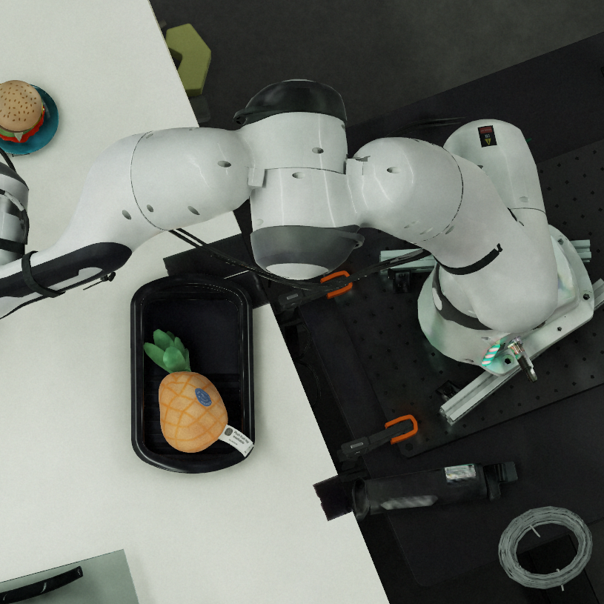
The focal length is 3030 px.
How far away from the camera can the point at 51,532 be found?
12.259 ft

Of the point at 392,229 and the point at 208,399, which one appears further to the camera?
the point at 208,399

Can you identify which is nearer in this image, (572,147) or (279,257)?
(279,257)

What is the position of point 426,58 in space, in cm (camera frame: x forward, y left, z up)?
(478.4, -19.7, 38.5)

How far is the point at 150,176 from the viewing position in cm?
325.3

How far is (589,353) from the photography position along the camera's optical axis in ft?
12.720

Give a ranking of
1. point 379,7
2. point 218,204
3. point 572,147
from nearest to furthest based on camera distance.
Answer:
point 218,204 → point 572,147 → point 379,7

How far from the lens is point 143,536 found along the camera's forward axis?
3741 mm

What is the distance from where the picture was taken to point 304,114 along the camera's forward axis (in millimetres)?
3268

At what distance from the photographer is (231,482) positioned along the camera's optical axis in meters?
3.768

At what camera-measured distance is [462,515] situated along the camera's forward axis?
381.6 cm

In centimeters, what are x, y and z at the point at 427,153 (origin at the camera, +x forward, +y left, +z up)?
(330.0, -13.6, 16.2)

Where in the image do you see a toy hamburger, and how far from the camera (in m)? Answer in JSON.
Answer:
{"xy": [14, 113], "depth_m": 3.831}

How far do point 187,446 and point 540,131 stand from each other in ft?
2.159

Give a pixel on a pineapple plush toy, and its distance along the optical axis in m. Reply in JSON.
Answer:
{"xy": [181, 423], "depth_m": 3.705}

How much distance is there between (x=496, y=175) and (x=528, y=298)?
14.9 centimetres

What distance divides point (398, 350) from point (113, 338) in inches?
14.35

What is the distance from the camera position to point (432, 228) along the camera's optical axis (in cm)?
332.4

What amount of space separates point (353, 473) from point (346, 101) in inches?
39.61
